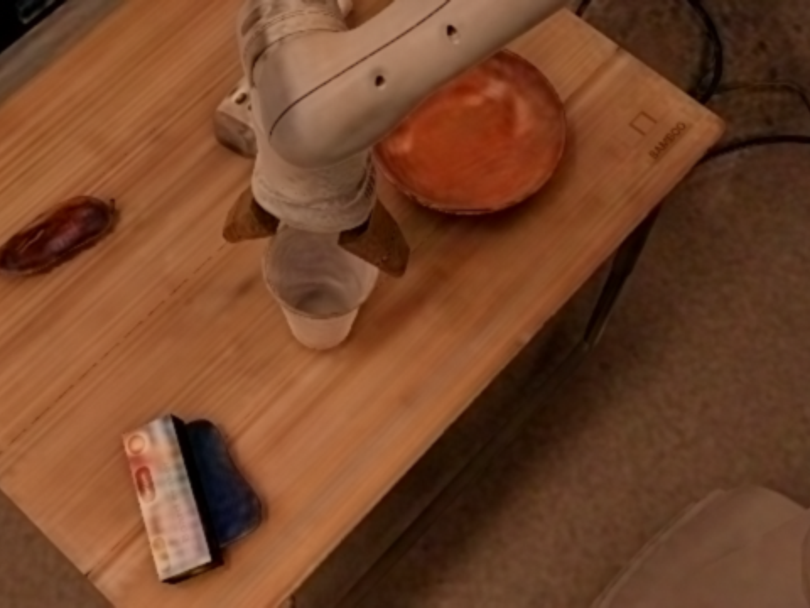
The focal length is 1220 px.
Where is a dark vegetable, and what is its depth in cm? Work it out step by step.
Pixel: (86, 213)
Edges: (38, 214), (62, 256)
Size in the image = sqrt((62 - 38)^2 + (256 - 214)^2) = 48 px
Actual size: about 4.7 cm
Distance from the camera = focal length * actual size / size in the image = 1220 * 4.7 / 48 = 119.5 cm
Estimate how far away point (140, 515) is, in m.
1.148
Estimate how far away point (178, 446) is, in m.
1.128
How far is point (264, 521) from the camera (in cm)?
114.4
